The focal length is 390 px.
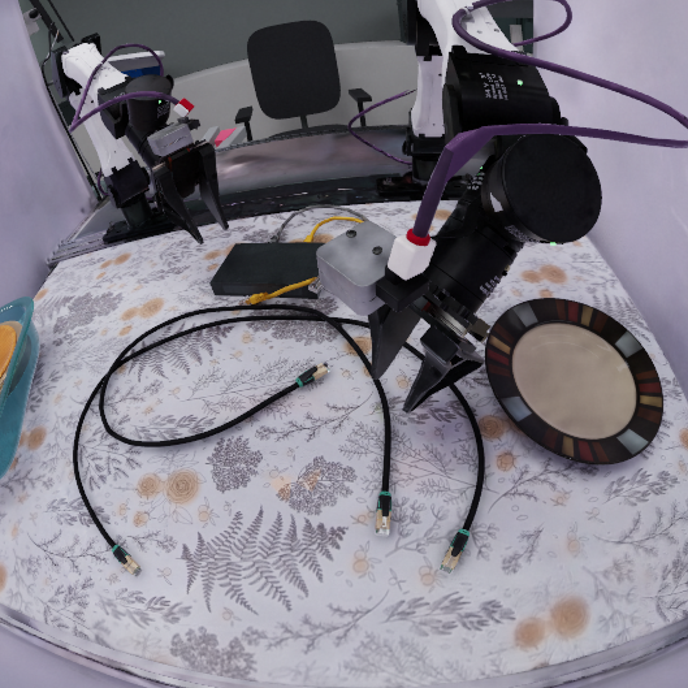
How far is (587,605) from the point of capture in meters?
0.232

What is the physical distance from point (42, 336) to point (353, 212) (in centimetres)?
60.1

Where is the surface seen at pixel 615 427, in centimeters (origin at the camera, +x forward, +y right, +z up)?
(33.0, 28.7, -8.0)

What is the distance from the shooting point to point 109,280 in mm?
623

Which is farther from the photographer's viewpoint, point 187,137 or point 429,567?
point 187,137

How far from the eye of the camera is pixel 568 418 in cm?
35.1

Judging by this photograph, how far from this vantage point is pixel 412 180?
700mm

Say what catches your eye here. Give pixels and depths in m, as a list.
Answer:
- inner black ethernet cable [177, 442]: 0.369 m
- brown rimmed plate [597, 392]: 0.367 m

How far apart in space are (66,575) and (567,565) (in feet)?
1.611

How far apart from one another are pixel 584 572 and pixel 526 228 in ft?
0.961

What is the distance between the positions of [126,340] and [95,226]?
0.543 metres

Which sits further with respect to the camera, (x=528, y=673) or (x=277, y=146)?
(x=277, y=146)

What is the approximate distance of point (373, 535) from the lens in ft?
0.995

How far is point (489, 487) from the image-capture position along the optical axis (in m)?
0.321

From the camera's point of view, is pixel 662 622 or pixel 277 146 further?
pixel 277 146

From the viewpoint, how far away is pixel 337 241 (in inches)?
8.24

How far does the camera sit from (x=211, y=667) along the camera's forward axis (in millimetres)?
226

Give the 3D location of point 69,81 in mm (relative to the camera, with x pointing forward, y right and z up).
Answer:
(468, -488, 502)
